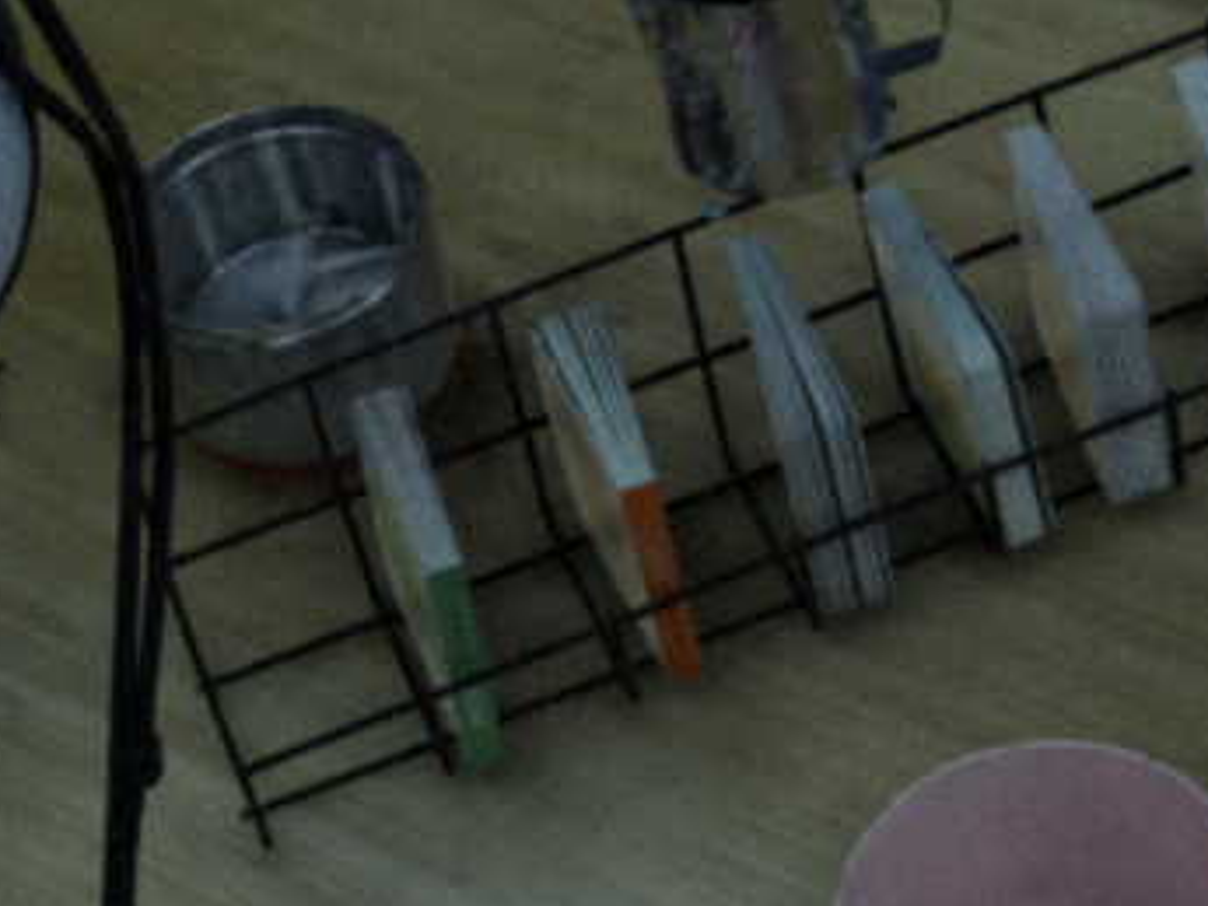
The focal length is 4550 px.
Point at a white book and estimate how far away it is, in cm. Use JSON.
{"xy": [1108, 358], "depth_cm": 148.8}
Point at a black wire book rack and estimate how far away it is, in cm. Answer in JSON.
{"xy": [425, 708], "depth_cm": 149.9}
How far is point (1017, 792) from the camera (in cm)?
138.6
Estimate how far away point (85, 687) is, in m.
1.601
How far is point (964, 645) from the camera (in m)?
1.517
